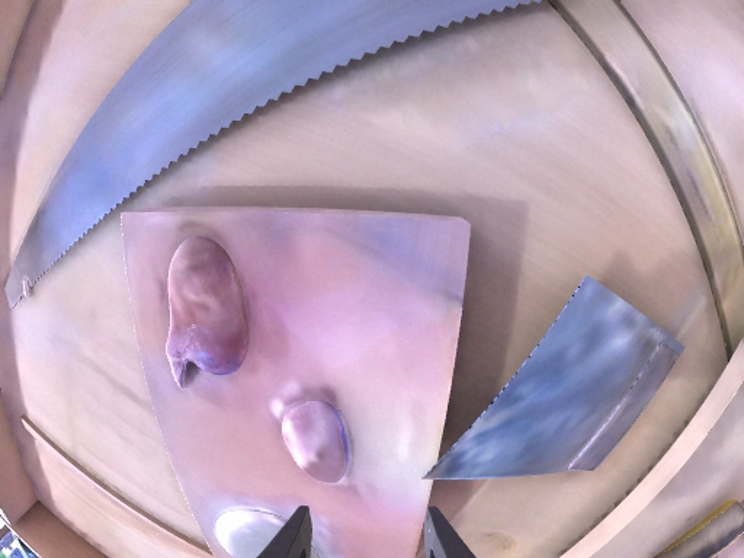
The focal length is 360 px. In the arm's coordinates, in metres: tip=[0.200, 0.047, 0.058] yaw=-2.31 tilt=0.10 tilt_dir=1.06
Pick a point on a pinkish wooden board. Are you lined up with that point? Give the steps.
Pinkish wooden board: at (253, 356)
Spot straight below the gripper: (379, 436)
Error right in the picture ≈ -0.054 m
Error up in the picture ≈ 0.036 m
Picture right, in the arm's axes = (cos(yaw), sin(yaw)) = (cos(-2.31), sin(-2.31)) = (-0.674, -0.739)
Picture up, in the arm's axes = (-sin(yaw), cos(yaw)) = (0.739, -0.674)
Move = error right × picture right + error up × picture up = -0.054 × (-0.674, -0.739) + 0.036 × (0.739, -0.674) = (0.063, 0.016) m
Goal = tip + move = (0.200, 0.047) + (0.063, 0.016) = (0.263, 0.063) m
Length of the move = √(0.063² + 0.016²) = 0.065 m
Lined up (within 0.02 m)? 0.065 ≥ 0.02, so no
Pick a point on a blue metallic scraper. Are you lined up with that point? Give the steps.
Blue metallic scraper: at (597, 404)
Spot straight below the gripper: (379, 436)
Error right in the picture ≈ 0.109 m
Error up in the picture ≈ 0.008 m
Picture right, in the arm's axes = (cos(yaw), sin(yaw)) = (cos(-2.31), sin(-2.31)) = (-0.674, -0.739)
Picture up, in the arm's axes = (-sin(yaw), cos(yaw)) = (0.739, -0.674)
Move = error right × picture right + error up × picture up = 0.109 × (-0.674, -0.739) + 0.008 × (0.739, -0.674) = (-0.068, -0.086) m
Goal = tip + move = (0.200, 0.047) + (-0.068, -0.086) = (0.132, -0.039) m
Length of the move = √((-0.068)² + (-0.086)²) = 0.110 m
Lined up (within 0.02 m)? 0.110 ≥ 0.02, so no
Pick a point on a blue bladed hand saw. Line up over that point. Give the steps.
Blue bladed hand saw: at (191, 86)
Spot straight below the gripper: (379, 436)
Error right in the picture ≈ -0.088 m
Error up in the picture ≈ 0.156 m
Picture right, in the arm's axes = (cos(yaw), sin(yaw)) = (cos(-2.31), sin(-2.31)) = (-0.674, -0.739)
Picture up, in the arm's axes = (-sin(yaw), cos(yaw)) = (0.739, -0.674)
Move = error right × picture right + error up × picture up = -0.088 × (-0.674, -0.739) + 0.156 × (0.739, -0.674) = (0.175, -0.040) m
Goal = tip + move = (0.200, 0.047) + (0.175, -0.040) = (0.375, 0.007) m
Length of the move = √(0.175² + (-0.040)²) = 0.180 m
Lined up before the move (within 0.02 m)? 0.180 ≥ 0.02, so no
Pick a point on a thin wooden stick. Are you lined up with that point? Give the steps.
Thin wooden stick: at (201, 550)
Spot straight below the gripper: (379, 436)
Error right in the picture ≈ -0.157 m
Error up in the picture ≈ -0.188 m
Picture right, in the arm's axes = (cos(yaw), sin(yaw)) = (cos(-2.31), sin(-2.31)) = (-0.674, -0.739)
Picture up, in the arm's axes = (-sin(yaw), cos(yaw)) = (0.739, -0.674)
Move = error right × picture right + error up × picture up = -0.157 × (-0.674, -0.739) + (-0.188) × (0.739, -0.674) = (-0.033, 0.243) m
Goal = tip + move = (0.200, 0.047) + (-0.033, 0.243) = (0.167, 0.290) m
Length of the move = √((-0.033)² + 0.243²) = 0.245 m
Lined up (within 0.02 m)? 0.245 ≥ 0.02, so no
